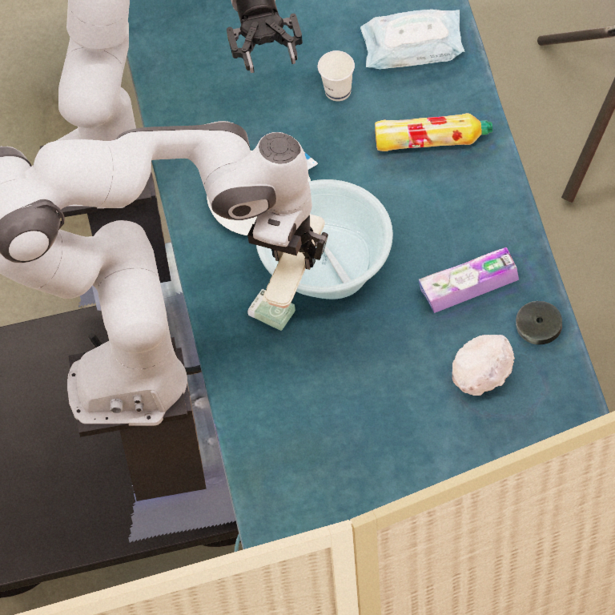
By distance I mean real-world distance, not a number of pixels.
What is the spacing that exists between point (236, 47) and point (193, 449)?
0.773m

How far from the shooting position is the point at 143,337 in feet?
13.132

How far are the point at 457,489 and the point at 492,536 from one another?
21.0 cm

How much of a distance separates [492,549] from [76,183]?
0.942 m

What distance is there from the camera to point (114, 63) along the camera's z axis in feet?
14.162

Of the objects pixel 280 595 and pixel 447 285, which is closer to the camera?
pixel 280 595

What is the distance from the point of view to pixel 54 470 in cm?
492.2

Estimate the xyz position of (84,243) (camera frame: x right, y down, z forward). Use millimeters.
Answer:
(-380, -109, 3970)

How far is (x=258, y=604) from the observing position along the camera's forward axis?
10.690ft

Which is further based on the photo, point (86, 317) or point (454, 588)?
point (86, 317)

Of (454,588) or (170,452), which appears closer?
(454,588)

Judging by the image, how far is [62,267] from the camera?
3.923 m

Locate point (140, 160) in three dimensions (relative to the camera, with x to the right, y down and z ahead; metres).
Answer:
(-0.277, -0.243, 3.856)

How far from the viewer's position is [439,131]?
180.71 inches

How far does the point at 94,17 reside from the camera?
13.585 feet

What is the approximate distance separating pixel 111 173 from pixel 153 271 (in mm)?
303

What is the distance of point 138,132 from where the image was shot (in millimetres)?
3923
